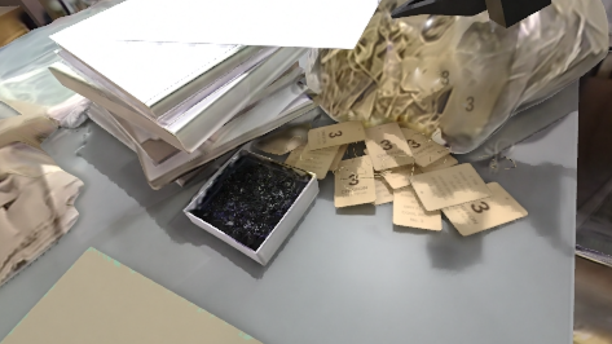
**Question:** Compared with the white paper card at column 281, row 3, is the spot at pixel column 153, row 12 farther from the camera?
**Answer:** yes

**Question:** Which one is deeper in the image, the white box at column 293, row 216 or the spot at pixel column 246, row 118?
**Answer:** the spot at pixel column 246, row 118

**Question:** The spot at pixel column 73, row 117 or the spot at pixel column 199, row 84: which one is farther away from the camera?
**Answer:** the spot at pixel column 73, row 117

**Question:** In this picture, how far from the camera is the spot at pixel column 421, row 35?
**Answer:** approx. 341 mm

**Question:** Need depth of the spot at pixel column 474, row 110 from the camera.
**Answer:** approx. 293 mm

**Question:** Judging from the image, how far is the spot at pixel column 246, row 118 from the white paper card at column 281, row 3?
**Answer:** approx. 127 mm

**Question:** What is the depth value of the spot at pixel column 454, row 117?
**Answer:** approx. 306 mm

